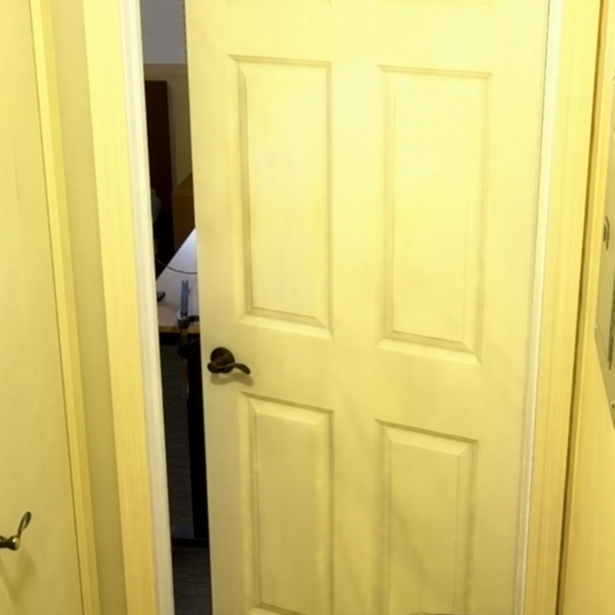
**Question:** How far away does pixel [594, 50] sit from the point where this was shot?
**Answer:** Approx. 2.23 m

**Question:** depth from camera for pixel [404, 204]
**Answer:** Approx. 2.58 m

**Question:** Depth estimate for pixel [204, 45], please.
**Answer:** Approx. 2.68 m

